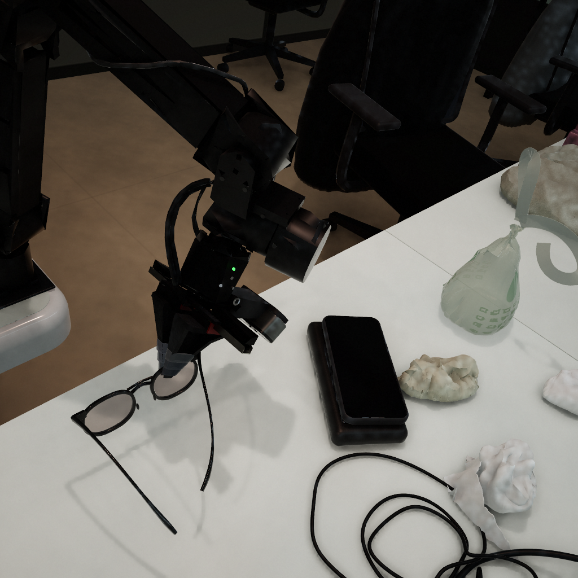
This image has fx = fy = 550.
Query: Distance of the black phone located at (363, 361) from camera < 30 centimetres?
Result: no
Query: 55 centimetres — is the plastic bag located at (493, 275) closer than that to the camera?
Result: no
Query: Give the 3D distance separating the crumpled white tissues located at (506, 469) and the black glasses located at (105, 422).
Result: The actual distance between the crumpled white tissues located at (506, 469) and the black glasses located at (105, 422) is close to 41.0 centimetres.
